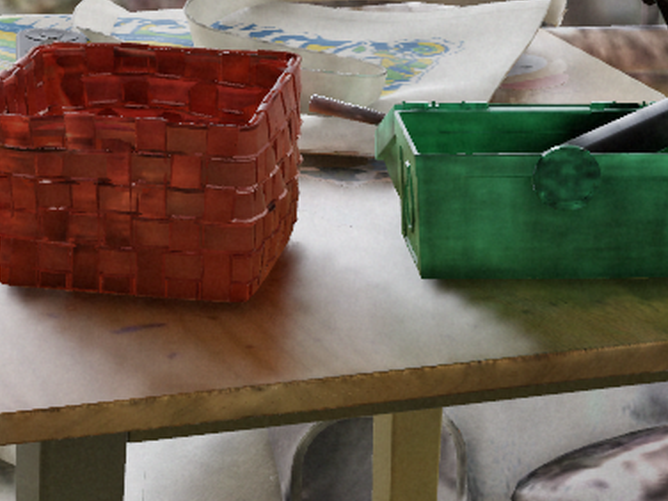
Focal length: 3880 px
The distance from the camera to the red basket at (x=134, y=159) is 1.68 meters.
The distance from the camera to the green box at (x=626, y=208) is 1.75 meters.
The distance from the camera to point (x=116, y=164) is 1.68 meters.
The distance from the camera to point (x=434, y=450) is 2.28 meters.
